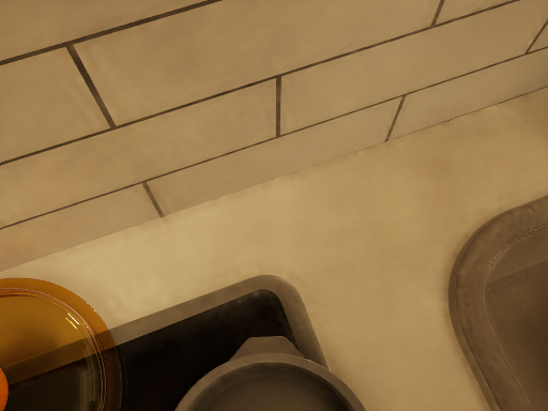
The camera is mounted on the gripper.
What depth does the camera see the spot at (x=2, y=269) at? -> About 0.213 meters
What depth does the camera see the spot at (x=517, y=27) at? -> About 0.186 meters
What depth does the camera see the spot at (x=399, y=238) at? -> About 0.219 meters
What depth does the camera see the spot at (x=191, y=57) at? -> About 0.139 meters
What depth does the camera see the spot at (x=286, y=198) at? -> About 0.225 meters
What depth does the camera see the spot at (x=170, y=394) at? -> About 0.194 meters
